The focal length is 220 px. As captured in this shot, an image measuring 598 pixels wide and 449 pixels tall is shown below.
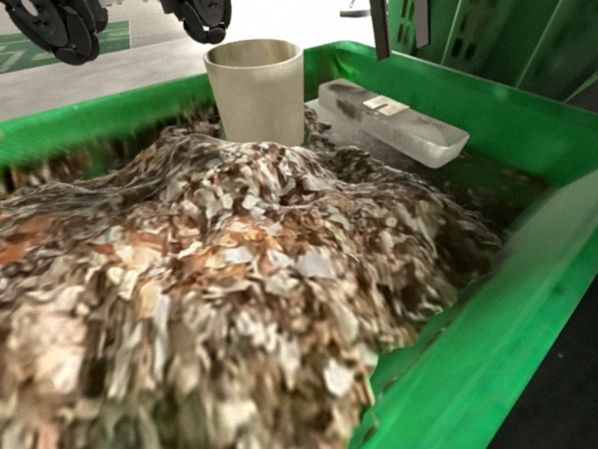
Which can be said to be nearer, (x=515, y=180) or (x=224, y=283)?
(x=224, y=283)

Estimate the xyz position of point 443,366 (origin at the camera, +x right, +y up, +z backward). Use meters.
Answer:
(0.064, -0.063, -0.099)

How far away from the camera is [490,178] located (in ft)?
0.76

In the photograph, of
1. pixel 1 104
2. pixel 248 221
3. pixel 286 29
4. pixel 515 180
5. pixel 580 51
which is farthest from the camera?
pixel 286 29

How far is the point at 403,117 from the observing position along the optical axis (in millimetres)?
266

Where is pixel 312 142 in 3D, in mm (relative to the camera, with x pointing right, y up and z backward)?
(16, 99, -270)

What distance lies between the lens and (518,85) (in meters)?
0.34

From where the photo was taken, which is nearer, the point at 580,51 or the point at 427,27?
the point at 427,27

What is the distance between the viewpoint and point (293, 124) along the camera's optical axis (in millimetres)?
237

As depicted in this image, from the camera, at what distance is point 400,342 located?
0.365 feet

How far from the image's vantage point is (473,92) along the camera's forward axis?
25.0cm

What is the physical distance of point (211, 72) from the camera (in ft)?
0.65

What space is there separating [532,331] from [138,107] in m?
0.36

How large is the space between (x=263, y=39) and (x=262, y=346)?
0.29m

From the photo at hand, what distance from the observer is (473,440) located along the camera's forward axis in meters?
0.07

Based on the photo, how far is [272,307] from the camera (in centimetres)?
9.8

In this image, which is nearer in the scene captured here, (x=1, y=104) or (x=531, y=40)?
(x=531, y=40)

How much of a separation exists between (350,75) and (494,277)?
0.36m

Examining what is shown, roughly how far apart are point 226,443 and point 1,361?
9.2 cm

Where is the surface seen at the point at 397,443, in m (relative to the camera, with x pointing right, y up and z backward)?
(0.035, -0.077, -0.079)

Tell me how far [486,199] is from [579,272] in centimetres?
12.5

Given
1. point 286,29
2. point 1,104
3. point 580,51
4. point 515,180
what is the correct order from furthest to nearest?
point 286,29, point 1,104, point 580,51, point 515,180

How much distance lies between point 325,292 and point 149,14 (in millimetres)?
1291
